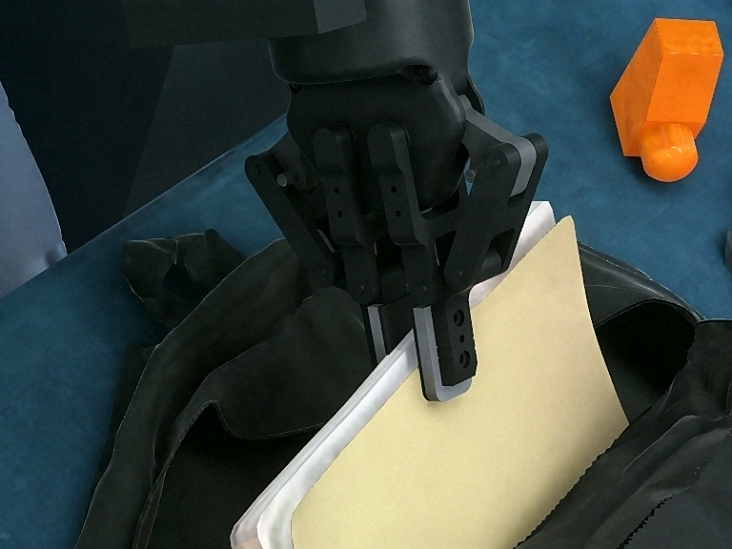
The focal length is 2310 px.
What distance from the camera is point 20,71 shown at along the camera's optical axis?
133.2 cm

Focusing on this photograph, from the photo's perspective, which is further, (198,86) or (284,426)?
(198,86)

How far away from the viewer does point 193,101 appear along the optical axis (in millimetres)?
1280

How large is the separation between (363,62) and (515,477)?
0.191 metres

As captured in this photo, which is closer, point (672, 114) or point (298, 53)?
point (298, 53)

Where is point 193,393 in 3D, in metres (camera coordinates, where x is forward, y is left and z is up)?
(0.973, 0.073, -0.050)

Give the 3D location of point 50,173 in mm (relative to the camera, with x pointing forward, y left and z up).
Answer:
(1368, 187, 60)

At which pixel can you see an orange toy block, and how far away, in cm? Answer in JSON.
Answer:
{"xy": [659, 85], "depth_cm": 109.8}

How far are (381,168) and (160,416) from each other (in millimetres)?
182

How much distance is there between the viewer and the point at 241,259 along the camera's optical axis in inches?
40.33

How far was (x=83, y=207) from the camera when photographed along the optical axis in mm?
1360

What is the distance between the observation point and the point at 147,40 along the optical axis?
810 mm

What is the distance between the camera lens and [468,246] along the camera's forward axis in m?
0.827

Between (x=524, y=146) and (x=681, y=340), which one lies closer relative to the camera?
(x=524, y=146)

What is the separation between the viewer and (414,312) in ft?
2.798

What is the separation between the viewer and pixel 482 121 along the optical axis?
824 millimetres

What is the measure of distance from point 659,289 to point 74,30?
1.324ft

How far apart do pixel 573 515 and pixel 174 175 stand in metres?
0.517
